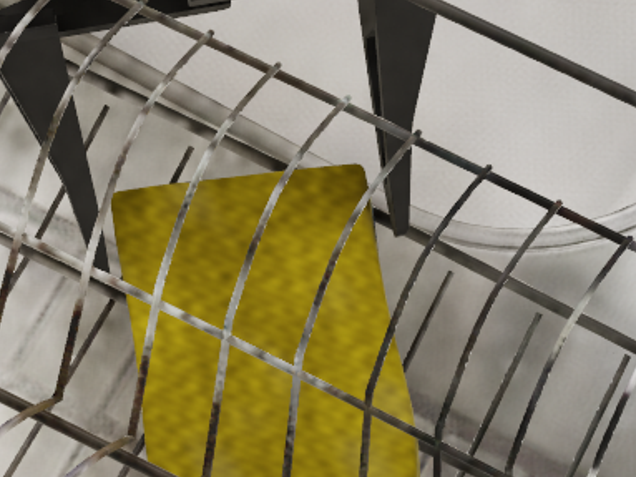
measured depth of the surface at (304, 288): 1.2 meters.
sensor-to-surface at (231, 414) distance: 1.2 meters.
the surface at (387, 404) distance from viewpoint: 1.2 meters.
camera-to-surface at (258, 186) distance: 1.2 meters.
the surface at (414, 429) depth (from camera): 1.1 meters.
the surface at (176, 25) z distance from camera: 1.1 meters.
